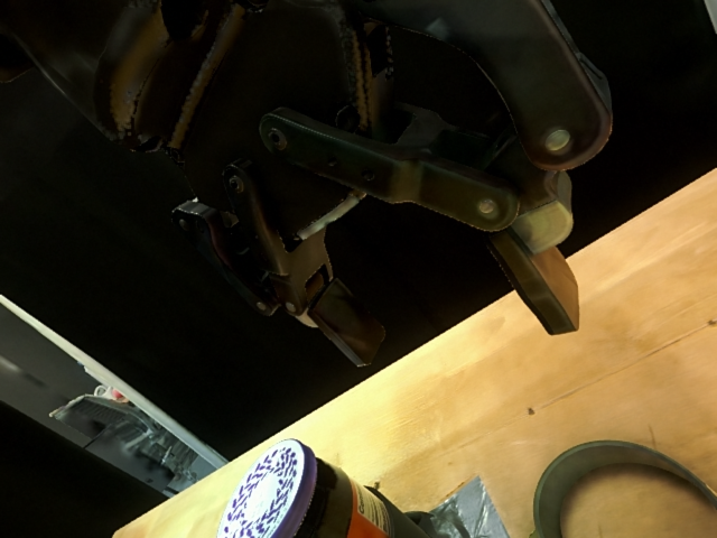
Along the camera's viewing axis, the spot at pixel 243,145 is 4.0 inches out.
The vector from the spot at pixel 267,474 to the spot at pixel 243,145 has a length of 7.3 inches.
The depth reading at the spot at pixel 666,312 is 10.1 inches.
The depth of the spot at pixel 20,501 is 23.1 inches.
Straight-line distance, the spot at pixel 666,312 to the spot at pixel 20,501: 37.7 inches.
